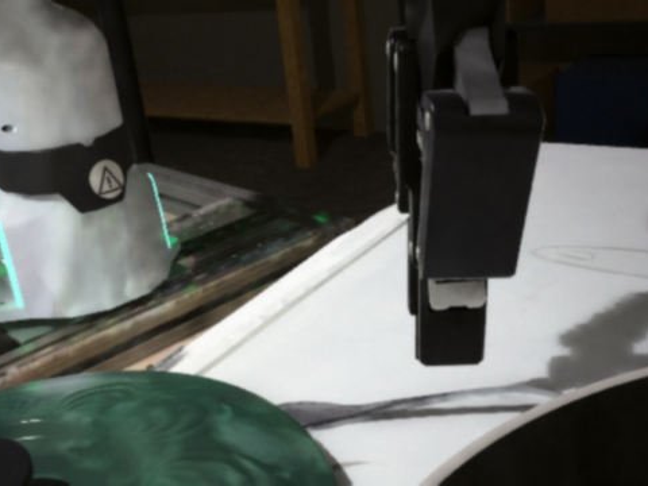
### How far away does the fork at <323, 412> sit from the point where this was shot?
(A) 56.5 centimeters (B) 33.1 centimeters
B

### How far away does the spot at <226, 444> sit from the point where this was shot?
(A) 14.8 centimeters (B) 106.9 centimeters (C) 55.3 centimeters (D) 28.6 centimeters
D

### How far away does the spot at <208, 481> sit from the point where this was shot?
(A) 26.4 centimeters (B) 47.6 centimeters (C) 14.6 centimeters
A

### How far away does the spot at <105, 478> sit from the point where this was shot?
(A) 15.6 centimeters (B) 50.1 centimeters (C) 27.9 centimeters
C

### How far away does the spot at <417, 11> sit from the point where this was shot?
(A) 115.4 centimeters (B) 68.4 centimeters (C) 24.1 centimeters (D) 40.6 centimeters
C

### How far away does the spot at <586, 213> sit from the point where this was shot?
(A) 49.3 centimeters (B) 31.2 centimeters
A

### Find the distance between the spot at <512, 155> and the camera.
(A) 20.2 centimeters (B) 11.1 centimeters (C) 36.8 centimeters (D) 66.8 centimeters
A

